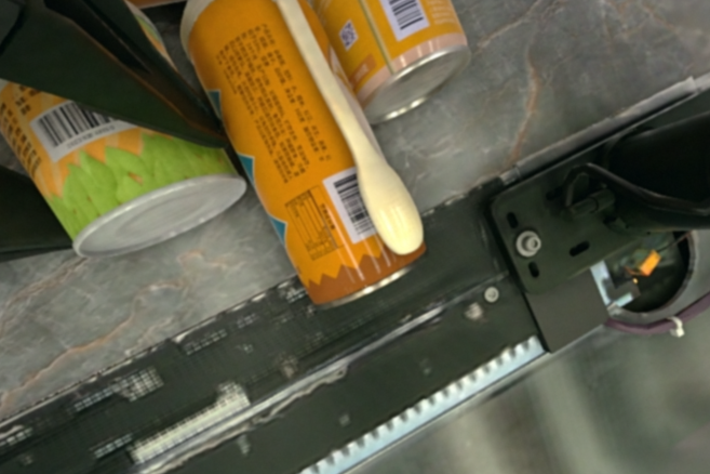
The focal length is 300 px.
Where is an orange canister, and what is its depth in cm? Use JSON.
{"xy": [272, 134], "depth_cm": 12.7}
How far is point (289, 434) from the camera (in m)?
0.19
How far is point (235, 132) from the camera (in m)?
0.14
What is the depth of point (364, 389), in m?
0.20
